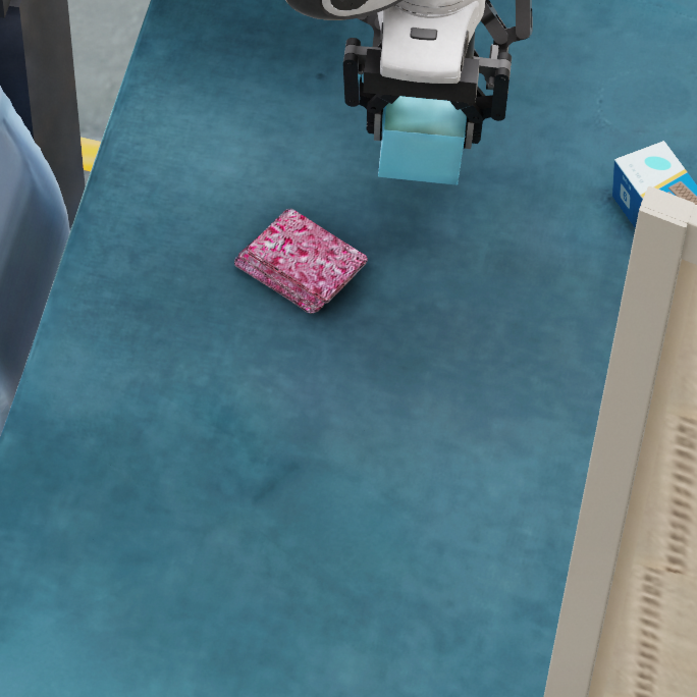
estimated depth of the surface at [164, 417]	325 centimetres
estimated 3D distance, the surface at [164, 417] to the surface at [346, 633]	26 centimetres
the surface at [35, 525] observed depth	318 centimetres
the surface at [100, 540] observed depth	318 centimetres
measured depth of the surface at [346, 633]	312 centimetres
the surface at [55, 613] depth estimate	313 centimetres
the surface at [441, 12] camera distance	307 centimetres
